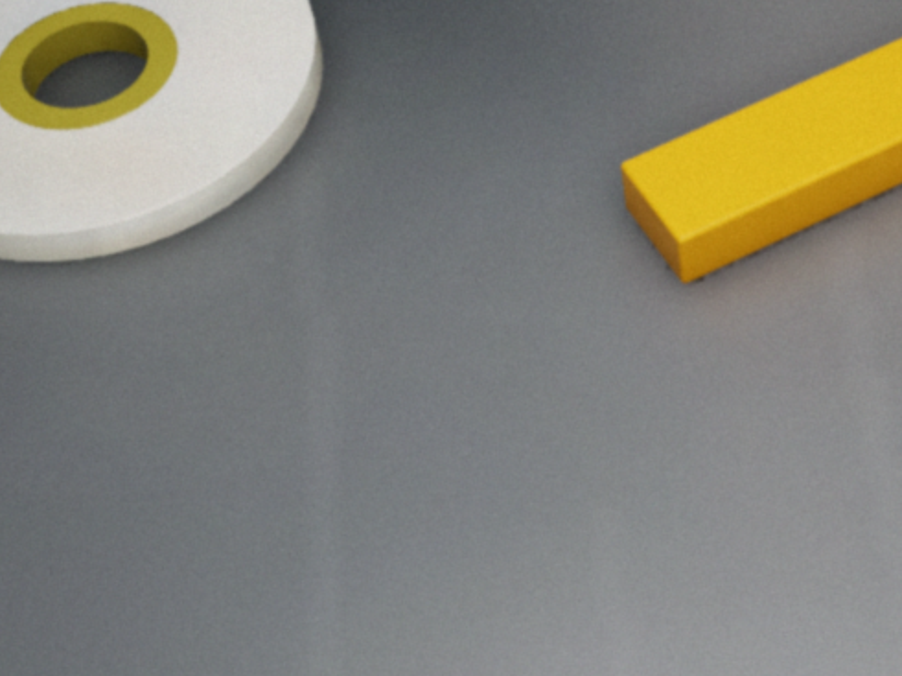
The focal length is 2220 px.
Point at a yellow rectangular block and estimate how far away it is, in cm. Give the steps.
Location: (691, 201)
Endpoints: (816, 75), (872, 197)
Size in the image = sqrt((872 - 816)^2 + (197 - 75)^2) = 134 px
Real size ≈ 3.0 cm
Distance from the camera = focal length * real size / size in the image = 2220 * 3.0 / 134 = 49.7 cm
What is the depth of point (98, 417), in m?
0.462
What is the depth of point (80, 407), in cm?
46.4
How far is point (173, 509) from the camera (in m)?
0.445
